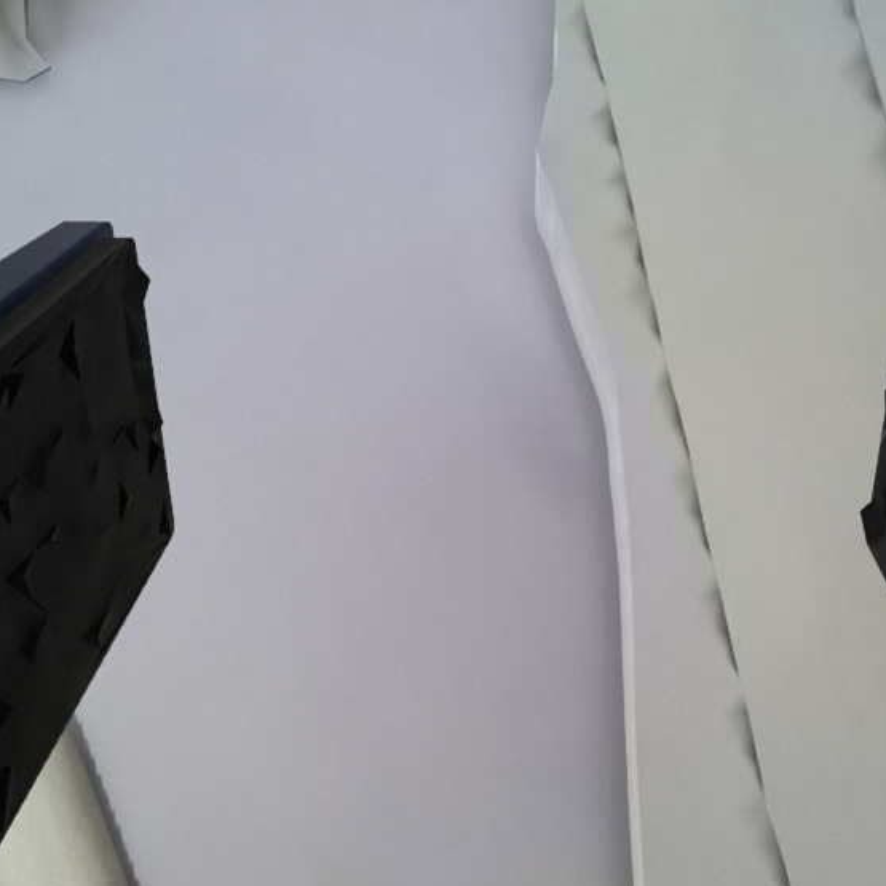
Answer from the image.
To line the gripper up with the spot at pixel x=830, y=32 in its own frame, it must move 0.7 cm up.
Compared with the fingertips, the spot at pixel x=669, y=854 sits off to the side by 3.6 cm right.
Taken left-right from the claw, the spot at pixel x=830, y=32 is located 6.9 cm right.
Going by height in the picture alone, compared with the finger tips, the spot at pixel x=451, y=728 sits lower.
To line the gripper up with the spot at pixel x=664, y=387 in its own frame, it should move 3.6 cm right and 7.6 cm down.
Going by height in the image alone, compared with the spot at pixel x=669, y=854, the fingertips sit higher.
